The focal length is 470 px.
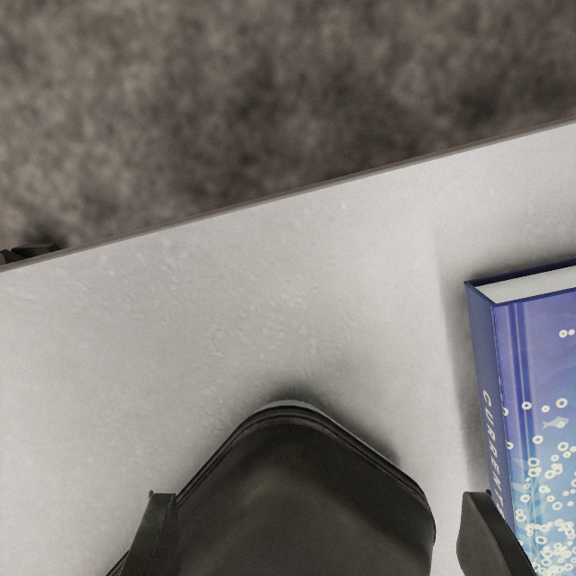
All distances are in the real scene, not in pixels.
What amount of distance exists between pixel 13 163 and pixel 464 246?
0.984 metres

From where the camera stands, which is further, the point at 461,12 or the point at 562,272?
the point at 461,12

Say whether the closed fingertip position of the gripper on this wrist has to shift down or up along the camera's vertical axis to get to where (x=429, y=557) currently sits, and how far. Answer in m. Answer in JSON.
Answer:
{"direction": "down", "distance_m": 0.044}

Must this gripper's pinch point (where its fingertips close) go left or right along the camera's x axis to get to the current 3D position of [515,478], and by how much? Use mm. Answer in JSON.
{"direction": "right", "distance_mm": 88}

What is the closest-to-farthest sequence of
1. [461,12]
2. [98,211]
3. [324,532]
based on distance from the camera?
[324,532] < [461,12] < [98,211]

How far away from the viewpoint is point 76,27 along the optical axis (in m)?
0.860

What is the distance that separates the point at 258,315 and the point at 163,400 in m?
0.065

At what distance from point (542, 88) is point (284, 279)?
90.7 cm

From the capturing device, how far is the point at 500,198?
0.657 ft

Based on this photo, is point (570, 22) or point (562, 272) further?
point (570, 22)

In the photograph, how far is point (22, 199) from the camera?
0.951 meters

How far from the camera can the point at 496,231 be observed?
8.05 inches

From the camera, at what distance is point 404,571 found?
187mm

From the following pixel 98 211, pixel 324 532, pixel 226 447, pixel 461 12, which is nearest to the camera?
pixel 324 532

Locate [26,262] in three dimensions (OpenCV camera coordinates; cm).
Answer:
(-11.8, -1.2, 21.1)

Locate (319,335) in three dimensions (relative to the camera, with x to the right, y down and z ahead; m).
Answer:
(0.015, 0.022, 0.219)

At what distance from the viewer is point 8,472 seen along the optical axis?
0.243 meters

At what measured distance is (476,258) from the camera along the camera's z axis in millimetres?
208

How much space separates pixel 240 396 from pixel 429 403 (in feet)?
0.304

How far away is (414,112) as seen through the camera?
897mm

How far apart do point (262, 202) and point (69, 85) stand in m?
0.870

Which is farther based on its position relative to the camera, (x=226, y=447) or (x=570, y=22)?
(x=570, y=22)

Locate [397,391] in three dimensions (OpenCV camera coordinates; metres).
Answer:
(0.053, 0.051, 0.227)

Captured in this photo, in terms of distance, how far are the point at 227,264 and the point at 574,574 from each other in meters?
0.213

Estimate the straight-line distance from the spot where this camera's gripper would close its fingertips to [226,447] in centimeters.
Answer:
6.2

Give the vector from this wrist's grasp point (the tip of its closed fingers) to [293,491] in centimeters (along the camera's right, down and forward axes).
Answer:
(-0.8, 1.0, 2.4)

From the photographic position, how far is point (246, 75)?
0.881 metres
